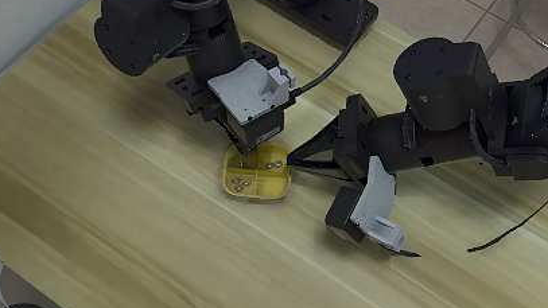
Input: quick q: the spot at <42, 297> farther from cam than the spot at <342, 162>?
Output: Yes
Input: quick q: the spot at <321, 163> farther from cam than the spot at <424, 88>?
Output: Yes
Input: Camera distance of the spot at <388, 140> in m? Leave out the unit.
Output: 0.628
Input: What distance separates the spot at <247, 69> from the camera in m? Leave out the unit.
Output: 0.647
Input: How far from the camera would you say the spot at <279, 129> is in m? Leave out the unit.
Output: 0.626
